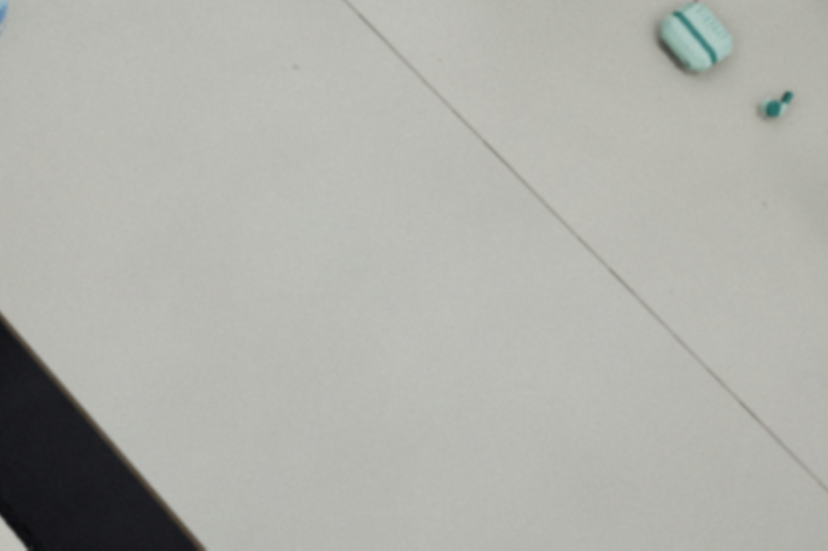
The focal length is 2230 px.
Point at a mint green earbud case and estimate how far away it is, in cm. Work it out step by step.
Pixel: (694, 43)
Opposite edges: (675, 11), (717, 61)
Size in pixels = √((717 - 675)² + (61 - 11)²) = 65 px
Physical size ≈ 5.5 cm
Depth = focal length × physical size / size in pixels = 2230 × 5.5 / 65 = 188.7 cm
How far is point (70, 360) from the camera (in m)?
1.753
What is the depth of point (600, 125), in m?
1.854
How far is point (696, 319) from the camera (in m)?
1.786
